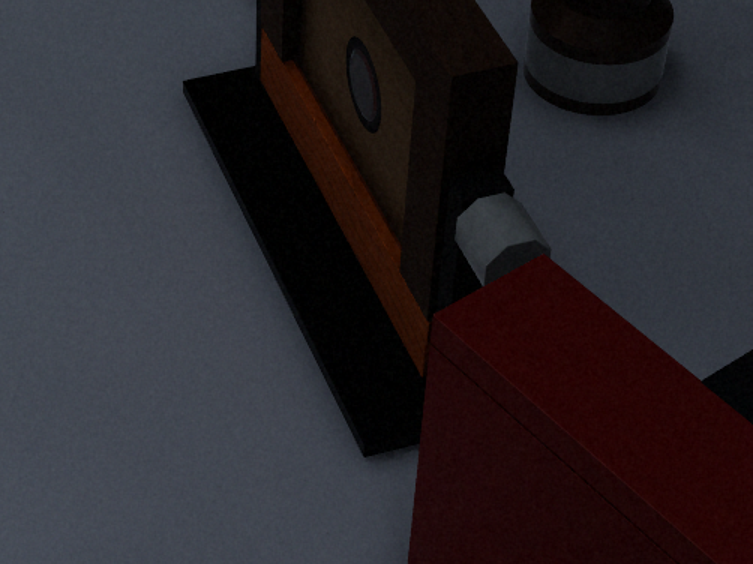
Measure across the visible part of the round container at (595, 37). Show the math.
Real size ~ 5.2 cm
Edge pixels: (526, 37), (670, 37)
Apparent size = 670 - 526 = 144 px
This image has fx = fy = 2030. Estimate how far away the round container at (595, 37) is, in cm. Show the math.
Depth = focal length * real size / apparent size = 2030 * 5.2 / 144 = 73.3 cm
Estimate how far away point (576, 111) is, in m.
0.751
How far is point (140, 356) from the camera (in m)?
0.667
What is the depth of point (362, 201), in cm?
66.3
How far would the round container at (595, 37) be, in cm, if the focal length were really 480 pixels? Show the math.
Depth = focal length * real size / apparent size = 480 * 5.2 / 144 = 17.3 cm
